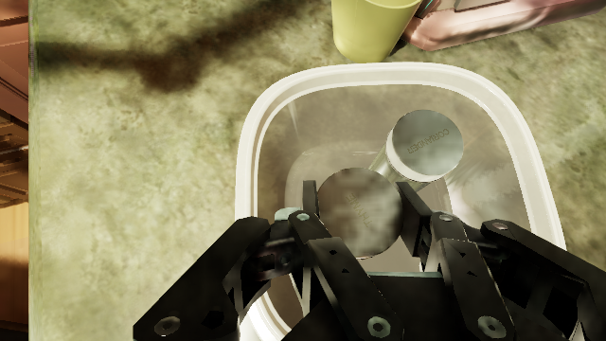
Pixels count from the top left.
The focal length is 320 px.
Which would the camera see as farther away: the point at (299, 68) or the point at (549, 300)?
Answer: The point at (299, 68).
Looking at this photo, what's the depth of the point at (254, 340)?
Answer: 238 millimeters.
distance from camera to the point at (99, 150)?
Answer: 283 millimeters.
